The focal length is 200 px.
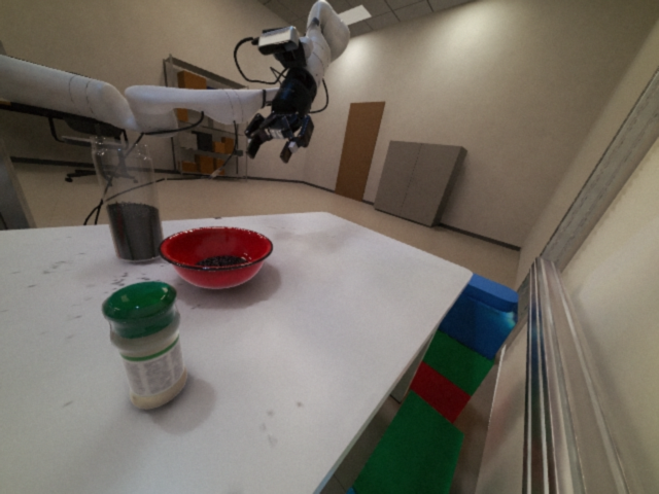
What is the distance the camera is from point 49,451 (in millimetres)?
136

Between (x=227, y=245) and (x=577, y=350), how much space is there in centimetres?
63.4

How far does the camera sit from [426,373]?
0.739 meters

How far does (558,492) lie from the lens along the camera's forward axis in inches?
6.62

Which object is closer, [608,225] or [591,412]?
[591,412]

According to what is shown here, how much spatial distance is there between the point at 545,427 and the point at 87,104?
3.320ft

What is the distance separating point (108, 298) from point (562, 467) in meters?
0.394

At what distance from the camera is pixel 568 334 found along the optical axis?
0.371m

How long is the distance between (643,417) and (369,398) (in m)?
0.346

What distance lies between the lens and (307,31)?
474 millimetres

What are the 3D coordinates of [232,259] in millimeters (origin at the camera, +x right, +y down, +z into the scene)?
(-178, 24, 375)

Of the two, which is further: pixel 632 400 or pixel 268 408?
pixel 632 400

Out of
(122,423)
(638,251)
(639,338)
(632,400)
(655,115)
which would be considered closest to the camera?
(122,423)

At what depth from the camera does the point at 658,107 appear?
60.7cm

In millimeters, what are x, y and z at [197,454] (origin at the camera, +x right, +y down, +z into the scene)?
(-95, 149, 147)

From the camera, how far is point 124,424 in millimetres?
155

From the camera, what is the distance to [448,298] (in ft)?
1.339
